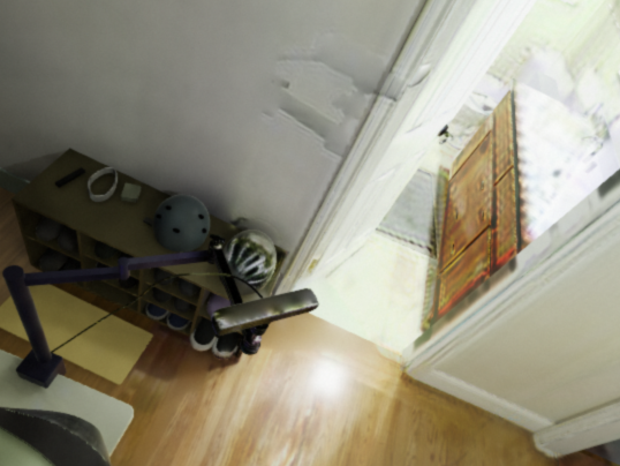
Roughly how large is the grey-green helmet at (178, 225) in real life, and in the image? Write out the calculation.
True span ≈ 22.7 cm
Edge pixels: (159, 243), (203, 204)
Apparent span = √((203 - 159)² + (243 - 204)²) = 59 px
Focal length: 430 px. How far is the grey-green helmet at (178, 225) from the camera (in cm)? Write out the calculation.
Depth = focal length × true span / apparent span = 430 × 22.7 / 59 = 165.4 cm
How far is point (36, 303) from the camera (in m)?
1.843
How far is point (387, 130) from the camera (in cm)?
145.1
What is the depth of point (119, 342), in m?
1.862
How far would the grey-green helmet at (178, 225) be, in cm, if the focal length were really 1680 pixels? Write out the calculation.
Depth = focal length × true span / apparent span = 1680 × 22.7 / 59 = 646.4 cm
